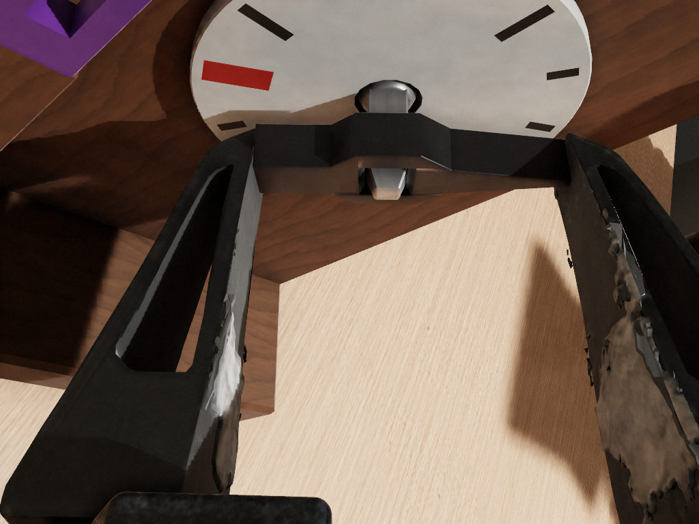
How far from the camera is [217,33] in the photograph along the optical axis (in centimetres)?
10.7

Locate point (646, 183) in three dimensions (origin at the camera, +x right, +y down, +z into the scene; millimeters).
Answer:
(244, -64, 593)

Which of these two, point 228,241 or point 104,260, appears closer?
point 228,241

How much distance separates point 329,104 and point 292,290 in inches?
5.97

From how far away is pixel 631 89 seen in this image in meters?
0.124

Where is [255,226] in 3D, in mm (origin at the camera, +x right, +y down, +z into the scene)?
(-15, -6, 117)

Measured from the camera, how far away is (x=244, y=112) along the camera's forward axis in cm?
12.5

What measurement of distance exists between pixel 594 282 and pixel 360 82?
4.8 centimetres

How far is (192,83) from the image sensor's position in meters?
0.118

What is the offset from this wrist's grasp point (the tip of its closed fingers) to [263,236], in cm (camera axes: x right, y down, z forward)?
(-3.1, 1.1, 5.6)

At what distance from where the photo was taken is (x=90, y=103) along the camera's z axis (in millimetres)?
128

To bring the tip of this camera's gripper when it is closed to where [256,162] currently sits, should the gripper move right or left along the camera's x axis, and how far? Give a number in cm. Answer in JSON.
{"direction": "left", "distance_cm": 2.5}

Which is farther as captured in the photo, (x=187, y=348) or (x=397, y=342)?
(x=397, y=342)

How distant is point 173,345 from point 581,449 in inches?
13.31

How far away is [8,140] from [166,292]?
36 mm

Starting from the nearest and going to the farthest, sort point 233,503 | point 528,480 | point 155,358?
point 233,503 → point 155,358 → point 528,480

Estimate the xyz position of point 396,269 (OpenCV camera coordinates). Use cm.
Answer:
(2.1, 0.3, 31.8)

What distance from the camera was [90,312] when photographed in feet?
0.532

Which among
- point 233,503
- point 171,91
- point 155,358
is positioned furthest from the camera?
point 171,91

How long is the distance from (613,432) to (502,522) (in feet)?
0.822

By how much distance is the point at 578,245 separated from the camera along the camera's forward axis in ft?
0.364

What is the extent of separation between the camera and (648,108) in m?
0.129

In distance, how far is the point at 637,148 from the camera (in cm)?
60.3

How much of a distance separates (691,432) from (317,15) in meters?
0.072

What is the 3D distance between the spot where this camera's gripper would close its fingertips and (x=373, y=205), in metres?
0.042

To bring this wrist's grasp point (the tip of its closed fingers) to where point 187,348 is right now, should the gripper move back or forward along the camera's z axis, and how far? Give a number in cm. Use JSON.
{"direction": "forward", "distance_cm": 5.7}

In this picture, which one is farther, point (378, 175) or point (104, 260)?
point (104, 260)
